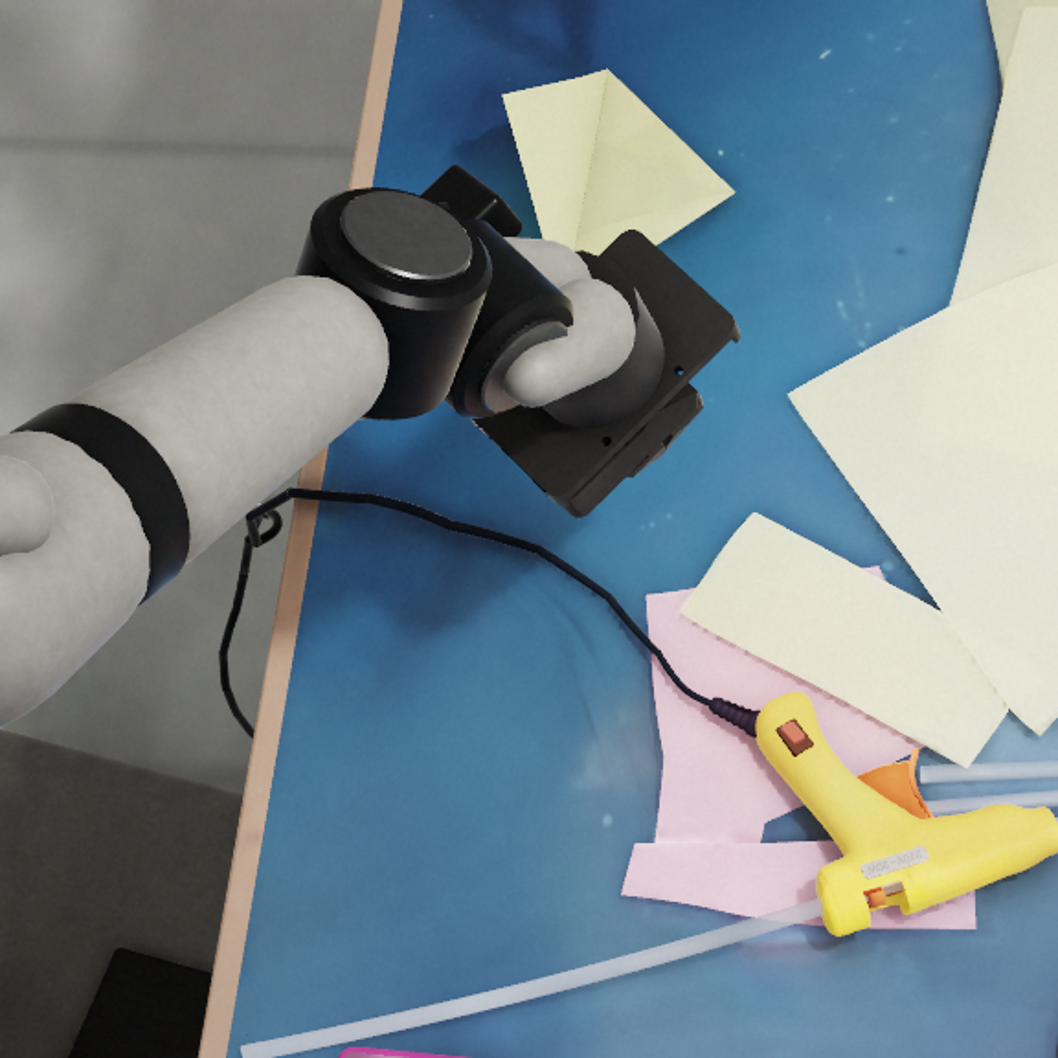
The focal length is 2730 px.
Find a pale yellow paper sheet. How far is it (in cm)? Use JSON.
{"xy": [897, 662], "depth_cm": 120.3}
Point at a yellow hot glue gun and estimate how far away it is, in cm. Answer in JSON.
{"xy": [889, 847], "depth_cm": 113.3}
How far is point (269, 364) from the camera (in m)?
0.855
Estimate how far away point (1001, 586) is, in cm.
121.9
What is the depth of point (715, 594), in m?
1.226
